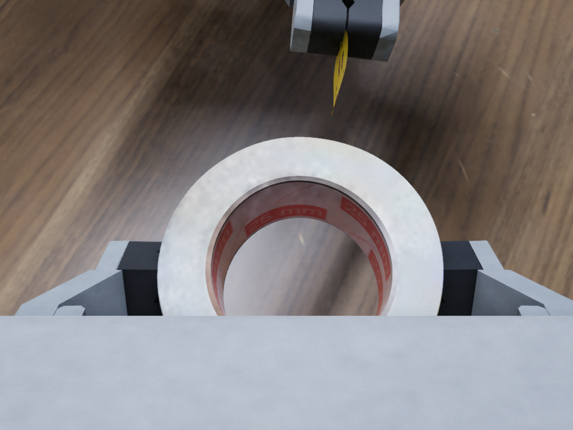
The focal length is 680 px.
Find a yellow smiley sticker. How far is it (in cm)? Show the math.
Pixel: (338, 80)
Endpoints: (331, 116), (346, 31)
Size in the image = √((346 - 331)² + (116 - 31)²) = 86 px
Physical size ≈ 2.4 cm
Depth = focal length × physical size / size in the image = 680 × 2.4 / 86 = 19.0 cm
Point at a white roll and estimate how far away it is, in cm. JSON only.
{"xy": [292, 163], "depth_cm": 16.6}
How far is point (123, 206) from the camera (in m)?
0.344
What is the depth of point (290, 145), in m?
0.168
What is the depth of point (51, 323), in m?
0.122
